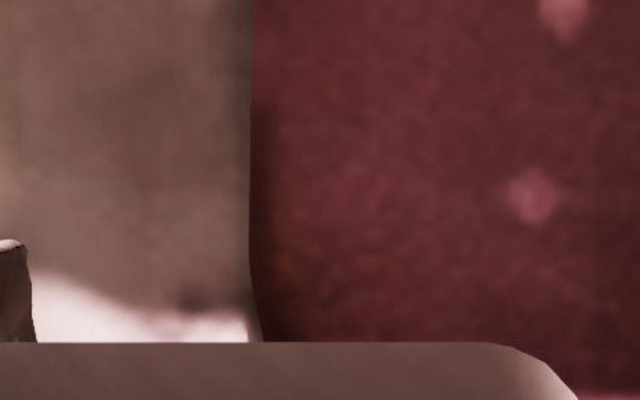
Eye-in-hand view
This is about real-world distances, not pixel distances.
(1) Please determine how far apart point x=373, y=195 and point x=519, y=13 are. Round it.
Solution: About 3 cm
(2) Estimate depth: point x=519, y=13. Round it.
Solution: About 11 cm
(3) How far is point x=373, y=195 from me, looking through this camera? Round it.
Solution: About 12 cm
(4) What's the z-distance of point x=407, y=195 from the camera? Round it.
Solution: About 12 cm
